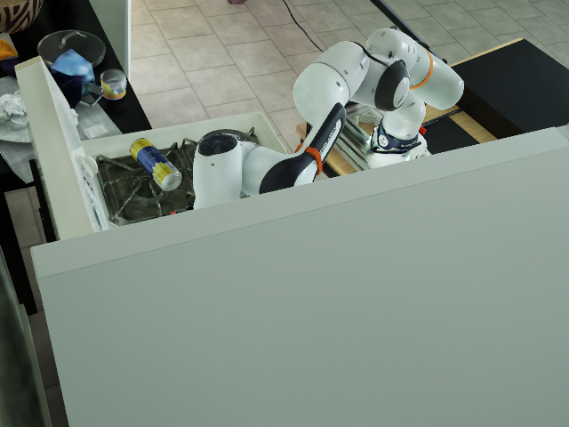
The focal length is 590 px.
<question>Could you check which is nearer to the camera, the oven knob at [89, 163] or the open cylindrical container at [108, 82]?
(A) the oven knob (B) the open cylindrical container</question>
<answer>A</answer>
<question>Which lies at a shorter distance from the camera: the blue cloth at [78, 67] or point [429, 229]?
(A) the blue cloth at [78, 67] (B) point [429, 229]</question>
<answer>B</answer>
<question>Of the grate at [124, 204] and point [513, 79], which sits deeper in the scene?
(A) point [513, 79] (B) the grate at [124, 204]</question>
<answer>A</answer>
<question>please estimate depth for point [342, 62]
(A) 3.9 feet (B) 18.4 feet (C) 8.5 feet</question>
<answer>A</answer>
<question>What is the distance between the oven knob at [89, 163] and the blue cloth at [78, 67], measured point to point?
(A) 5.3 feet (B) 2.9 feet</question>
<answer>B</answer>
